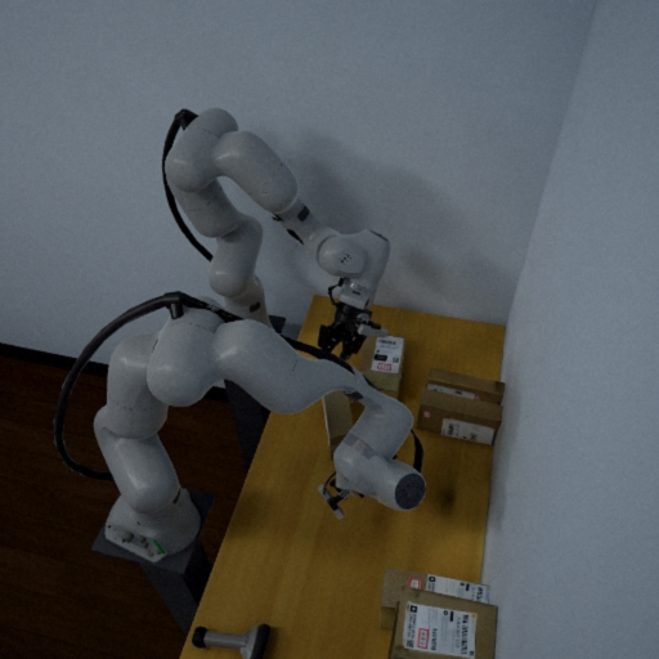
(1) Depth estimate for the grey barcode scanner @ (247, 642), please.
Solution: I'd say 1.31 m.
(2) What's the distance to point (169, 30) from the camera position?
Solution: About 1.49 m.
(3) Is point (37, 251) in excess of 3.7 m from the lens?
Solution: No
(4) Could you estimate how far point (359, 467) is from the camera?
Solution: It's about 1.17 m away.
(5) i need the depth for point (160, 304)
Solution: I'd estimate 1.08 m.
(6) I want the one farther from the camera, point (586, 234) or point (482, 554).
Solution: That would be point (482, 554).
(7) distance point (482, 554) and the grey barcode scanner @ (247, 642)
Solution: Just about 0.56 m.
